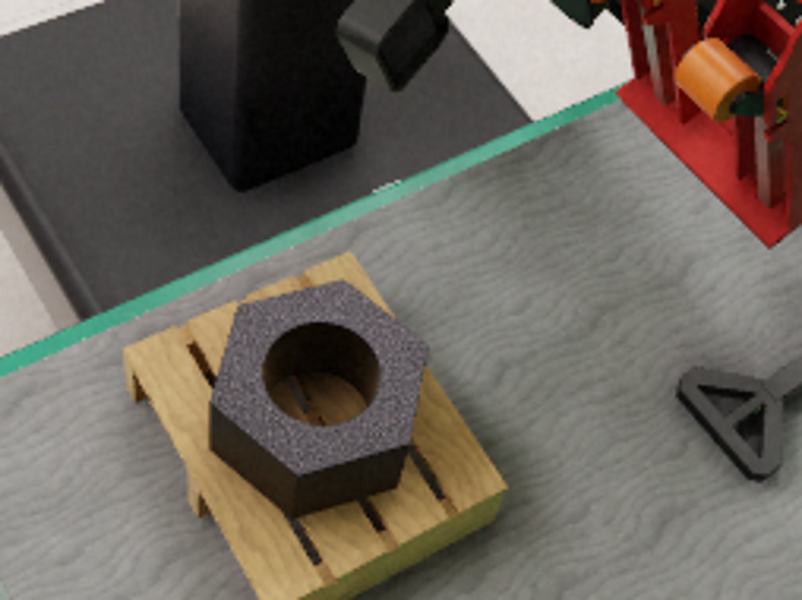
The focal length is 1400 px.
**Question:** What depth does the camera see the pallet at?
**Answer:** 62.3 cm

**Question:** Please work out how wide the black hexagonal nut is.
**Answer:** 8.4 cm

